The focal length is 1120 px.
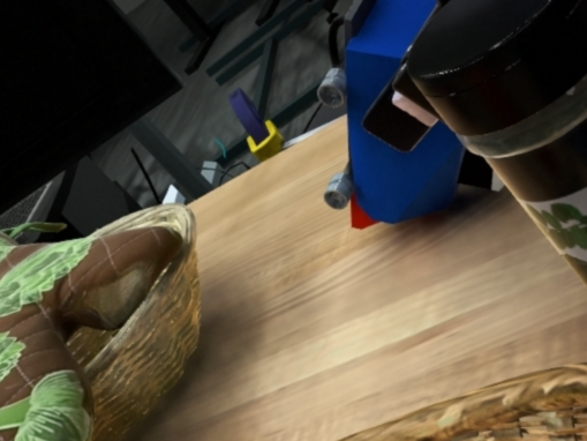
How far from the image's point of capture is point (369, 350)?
44.9cm

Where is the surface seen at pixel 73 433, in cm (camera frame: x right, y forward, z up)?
(-8.2, 41.7, -7.9)

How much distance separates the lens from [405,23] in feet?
1.445

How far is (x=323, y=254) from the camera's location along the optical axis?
0.543 meters

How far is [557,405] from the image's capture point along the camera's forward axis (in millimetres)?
254

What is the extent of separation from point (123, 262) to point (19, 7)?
4.220ft

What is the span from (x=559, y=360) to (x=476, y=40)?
5.53 inches

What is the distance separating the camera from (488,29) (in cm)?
26.6

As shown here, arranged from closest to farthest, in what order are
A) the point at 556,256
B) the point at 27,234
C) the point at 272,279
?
the point at 556,256 < the point at 272,279 < the point at 27,234

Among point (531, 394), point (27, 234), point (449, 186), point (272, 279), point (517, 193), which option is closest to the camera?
point (531, 394)

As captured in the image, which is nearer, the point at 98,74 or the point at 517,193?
the point at 517,193

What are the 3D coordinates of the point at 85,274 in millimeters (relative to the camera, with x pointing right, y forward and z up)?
(-94, 506, -24)

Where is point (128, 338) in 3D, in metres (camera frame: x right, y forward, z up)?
(-0.072, 0.487, -0.051)

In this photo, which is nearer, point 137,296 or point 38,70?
point 137,296

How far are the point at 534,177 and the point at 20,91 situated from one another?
1589 mm

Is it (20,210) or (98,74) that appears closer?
(98,74)

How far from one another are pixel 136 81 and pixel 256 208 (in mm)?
1159

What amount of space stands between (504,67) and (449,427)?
0.301ft

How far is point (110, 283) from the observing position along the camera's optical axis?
49.7 cm

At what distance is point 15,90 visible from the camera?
5.826 ft

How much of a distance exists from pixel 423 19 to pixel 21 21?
1363mm

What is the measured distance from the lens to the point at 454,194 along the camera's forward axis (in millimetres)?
491

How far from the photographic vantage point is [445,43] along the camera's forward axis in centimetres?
27.8
